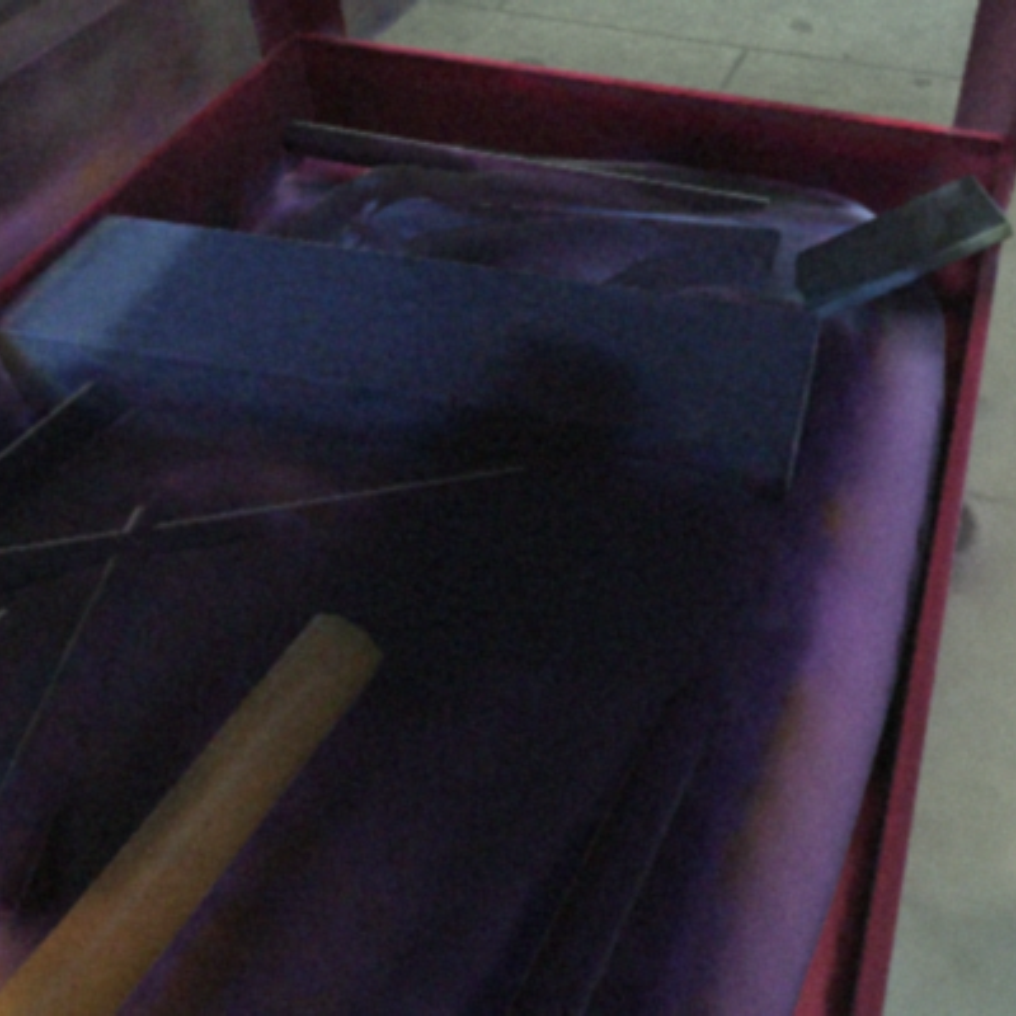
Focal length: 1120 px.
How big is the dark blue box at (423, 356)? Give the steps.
True span ≈ 28.3 cm
Edges: (7, 303), (804, 406)
Span in pixels = √((804 − 7)² + (406 − 303)²) = 804 px
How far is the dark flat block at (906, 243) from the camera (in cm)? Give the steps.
True span ≈ 7.8 cm
Edges: (802, 291), (994, 203)
Span in pixels = √((994 − 802)² + (291 − 203)²) = 211 px
Distance from the camera = focal length × true span ÷ span in pixels = 1120 × 7.8 ÷ 211 = 41.4 cm
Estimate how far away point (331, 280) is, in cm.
40.6
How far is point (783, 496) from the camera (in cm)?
36.2
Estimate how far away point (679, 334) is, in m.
0.387
